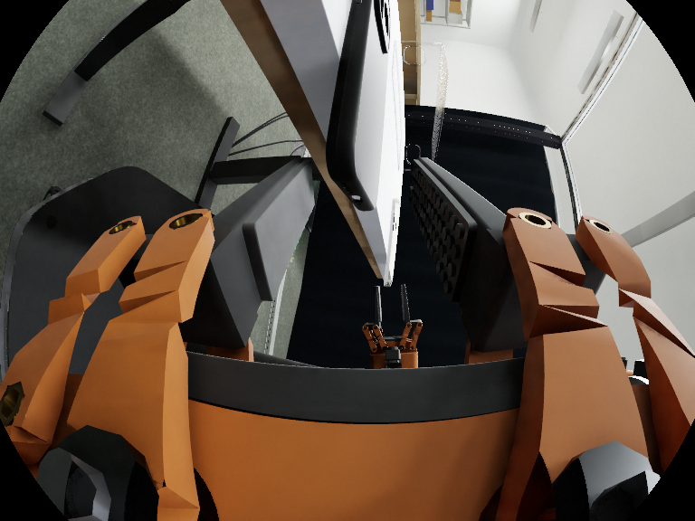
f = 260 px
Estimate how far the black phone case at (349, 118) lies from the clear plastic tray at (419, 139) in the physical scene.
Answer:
0.373 m.
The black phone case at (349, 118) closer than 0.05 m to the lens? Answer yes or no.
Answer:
No.
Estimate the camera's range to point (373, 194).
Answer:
0.140 m.
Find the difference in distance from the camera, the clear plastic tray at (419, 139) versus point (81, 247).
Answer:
0.231 m.
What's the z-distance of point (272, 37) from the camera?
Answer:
0.081 m.
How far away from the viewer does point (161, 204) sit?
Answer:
0.280 m.
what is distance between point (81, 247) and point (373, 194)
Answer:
0.291 m.
